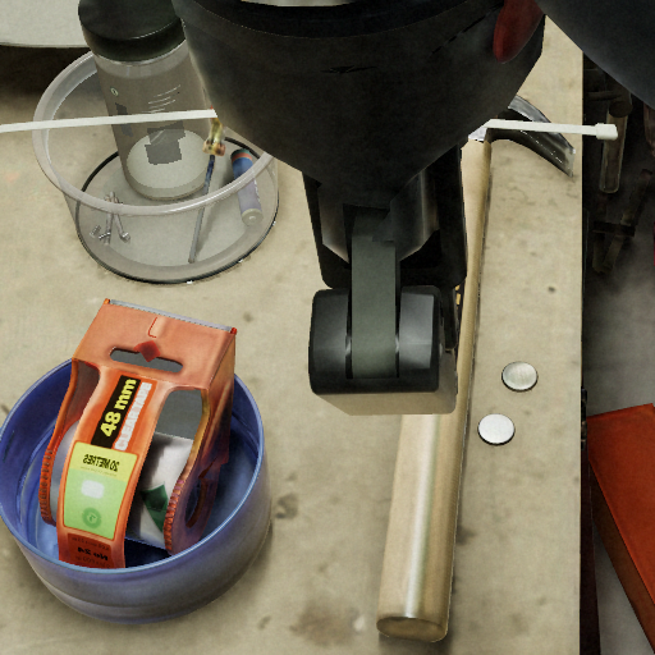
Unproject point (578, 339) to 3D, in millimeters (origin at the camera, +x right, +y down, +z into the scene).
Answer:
(112, 5, 626)

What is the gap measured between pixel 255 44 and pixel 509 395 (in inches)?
15.01

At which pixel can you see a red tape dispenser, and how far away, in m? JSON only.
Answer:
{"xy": [132, 449], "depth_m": 0.527}

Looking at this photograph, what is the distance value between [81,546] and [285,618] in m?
0.09

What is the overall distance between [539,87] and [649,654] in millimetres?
943

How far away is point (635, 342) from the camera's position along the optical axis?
1752mm

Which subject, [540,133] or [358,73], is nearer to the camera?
[358,73]

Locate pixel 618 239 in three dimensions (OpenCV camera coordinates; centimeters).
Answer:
(37.2, -11.2, 180.0)

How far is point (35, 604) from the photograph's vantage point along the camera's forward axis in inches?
22.19

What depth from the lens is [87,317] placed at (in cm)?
65.2

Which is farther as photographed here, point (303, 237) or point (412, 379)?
point (303, 237)

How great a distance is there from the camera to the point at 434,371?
0.939ft

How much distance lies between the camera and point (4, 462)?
21.98 inches

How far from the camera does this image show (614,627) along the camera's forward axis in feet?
5.02

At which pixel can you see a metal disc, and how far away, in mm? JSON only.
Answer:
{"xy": [493, 424], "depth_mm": 598}

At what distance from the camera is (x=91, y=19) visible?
61.4 centimetres

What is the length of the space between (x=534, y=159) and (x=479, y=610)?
0.807ft

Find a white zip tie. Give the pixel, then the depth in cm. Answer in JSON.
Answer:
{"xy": [97, 122], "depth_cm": 63.7}

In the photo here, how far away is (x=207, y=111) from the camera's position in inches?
24.98
